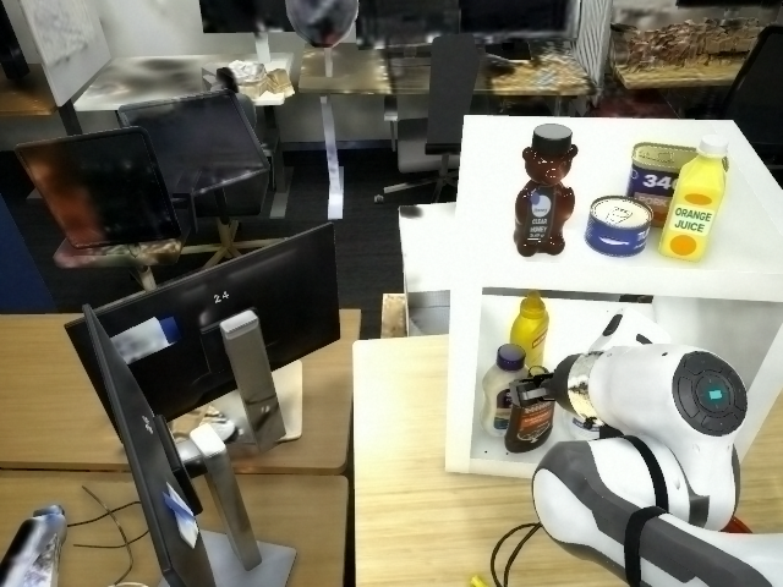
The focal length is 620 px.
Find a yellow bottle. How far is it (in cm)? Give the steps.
Pixel: (688, 234)
Opposite edges: (679, 259), (709, 158)
Apparent size = sqrt((709 - 679)**2 + (259 - 158)**2) = 105 px
Actual size ~ 11.4 cm
Distance from the camera = focal length * actual size / apparent size = 620 * 11.4 / 105 = 67.3 cm
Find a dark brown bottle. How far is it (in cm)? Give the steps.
Pixel: (537, 230)
Opposite edges: (516, 197), (574, 201)
Apparent size = sqrt((574 - 516)**2 + (201 - 197)**2) = 58 px
Actual size ~ 6.2 cm
Distance from the camera = focal length * actual size / apparent size = 620 * 6.2 / 58 = 66.3 cm
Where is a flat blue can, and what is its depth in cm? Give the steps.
Pixel: (609, 224)
Opposite edges: (588, 220), (648, 232)
Apparent size = sqrt((648 - 588)**2 + (232 - 220)**2) = 61 px
Actual size ~ 6.4 cm
Distance from the camera = focal length * actual size / apparent size = 620 * 6.4 / 61 = 65.0 cm
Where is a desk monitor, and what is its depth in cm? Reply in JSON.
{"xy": [155, 477], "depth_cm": 77.6}
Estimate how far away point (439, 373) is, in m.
1.115
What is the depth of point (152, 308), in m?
1.100
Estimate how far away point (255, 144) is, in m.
2.458
